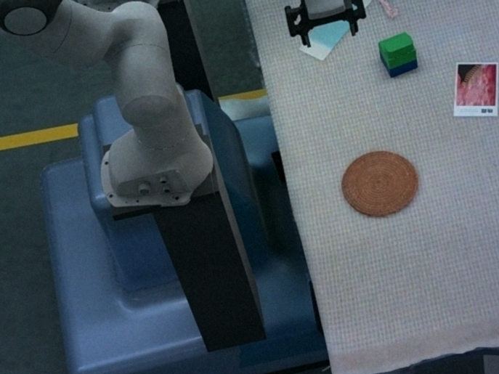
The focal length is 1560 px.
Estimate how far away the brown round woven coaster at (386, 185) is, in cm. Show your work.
Real size ≈ 16.0 cm
Opposite edges: (341, 183), (418, 183)
Size in pixels = 418 - 341 = 77 px
Depth = focal length · real size / size in pixels = 1560 · 16.0 / 77 = 324.2 cm
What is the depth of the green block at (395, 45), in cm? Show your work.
Real size ≈ 6.5 cm
Opposite edges: (392, 36), (403, 63)
Size in pixels = √((403 - 392)² + (63 - 36)²) = 29 px
Depth = focal length · real size / size in pixels = 1560 · 6.5 / 29 = 349.7 cm
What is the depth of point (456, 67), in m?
3.370
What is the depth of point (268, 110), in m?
4.138
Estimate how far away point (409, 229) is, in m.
3.174
